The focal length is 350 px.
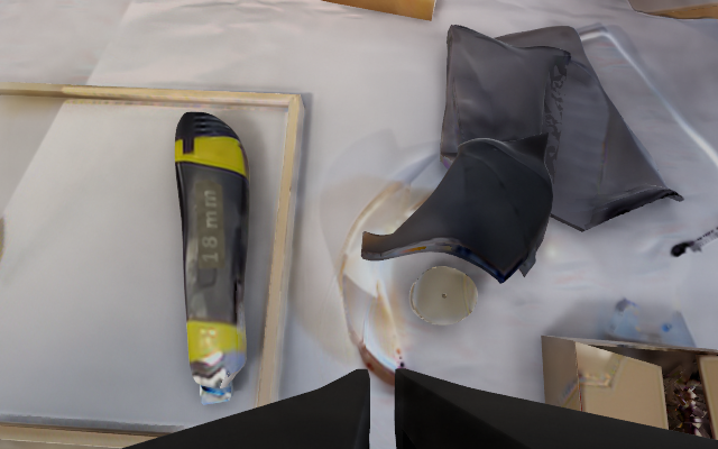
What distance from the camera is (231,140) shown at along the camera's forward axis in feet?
0.679

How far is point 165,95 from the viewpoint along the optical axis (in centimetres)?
23.1

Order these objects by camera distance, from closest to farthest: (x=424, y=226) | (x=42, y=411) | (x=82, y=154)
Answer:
1. (x=424, y=226)
2. (x=42, y=411)
3. (x=82, y=154)

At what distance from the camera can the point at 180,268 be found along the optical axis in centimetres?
20.3

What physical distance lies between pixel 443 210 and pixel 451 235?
0.76 inches

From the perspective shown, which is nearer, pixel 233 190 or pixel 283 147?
pixel 233 190

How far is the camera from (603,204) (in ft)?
0.694

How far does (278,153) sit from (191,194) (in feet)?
0.192

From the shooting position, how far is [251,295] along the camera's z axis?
198mm

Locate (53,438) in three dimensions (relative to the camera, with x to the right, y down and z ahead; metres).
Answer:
(-0.149, 0.104, 0.173)

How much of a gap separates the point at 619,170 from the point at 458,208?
15.2cm

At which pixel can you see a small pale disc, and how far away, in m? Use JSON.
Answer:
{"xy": [432, 299], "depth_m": 0.192}

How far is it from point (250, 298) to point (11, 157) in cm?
18.3

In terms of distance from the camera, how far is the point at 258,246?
20.7cm

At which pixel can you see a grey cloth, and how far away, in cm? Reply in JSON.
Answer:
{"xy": [544, 137], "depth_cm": 20.0}

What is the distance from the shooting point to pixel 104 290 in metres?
0.200

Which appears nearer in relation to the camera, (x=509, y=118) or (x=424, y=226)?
(x=424, y=226)

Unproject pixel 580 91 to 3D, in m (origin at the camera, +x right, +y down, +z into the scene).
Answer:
(0.152, -0.091, 0.242)

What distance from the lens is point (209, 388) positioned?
17.5 centimetres
